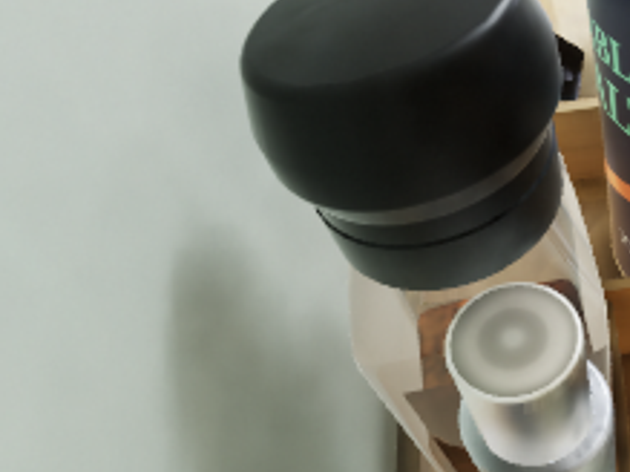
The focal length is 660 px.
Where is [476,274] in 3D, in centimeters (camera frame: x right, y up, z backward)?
(2.8, -0.6, -11.2)

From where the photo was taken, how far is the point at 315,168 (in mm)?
95

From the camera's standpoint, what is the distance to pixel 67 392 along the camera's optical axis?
0.089 metres

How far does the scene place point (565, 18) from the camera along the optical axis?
0.386 m

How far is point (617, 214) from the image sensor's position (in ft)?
0.732

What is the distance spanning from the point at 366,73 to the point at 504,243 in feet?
0.132

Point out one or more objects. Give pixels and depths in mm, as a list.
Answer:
- slim silver mill (507, 430): 84 mm

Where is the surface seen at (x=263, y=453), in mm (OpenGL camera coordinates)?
(-12, -45, -134)

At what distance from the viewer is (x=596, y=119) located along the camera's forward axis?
0.259m

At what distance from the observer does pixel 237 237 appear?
0.466 feet

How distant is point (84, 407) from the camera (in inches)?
3.61

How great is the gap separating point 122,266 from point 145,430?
2.7cm

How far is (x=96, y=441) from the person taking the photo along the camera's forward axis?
0.302ft
